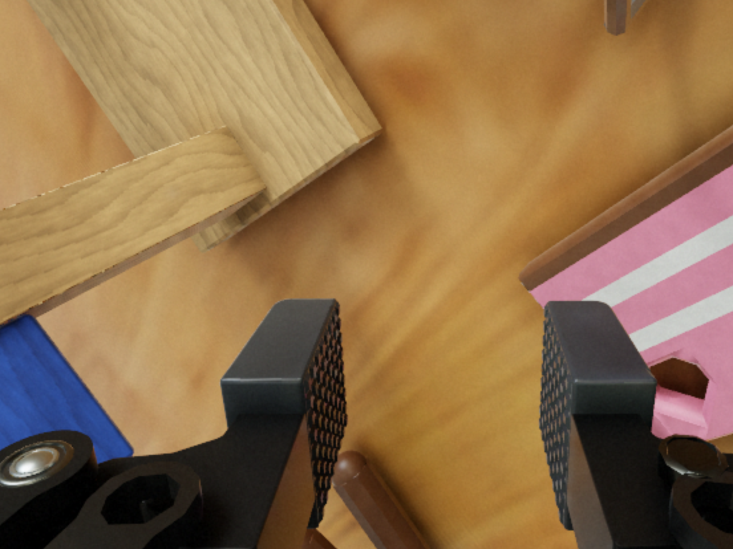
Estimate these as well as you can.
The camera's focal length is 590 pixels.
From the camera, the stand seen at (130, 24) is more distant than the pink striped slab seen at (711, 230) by 7.5 cm.
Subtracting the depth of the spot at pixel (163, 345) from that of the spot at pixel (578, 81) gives -19.3 cm.
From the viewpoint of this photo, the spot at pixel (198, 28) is 16.7 cm away.
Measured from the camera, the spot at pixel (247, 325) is 25.6 cm away.
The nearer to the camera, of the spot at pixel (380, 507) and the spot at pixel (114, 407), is the spot at pixel (380, 507).
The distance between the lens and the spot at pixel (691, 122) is 11.0 cm.
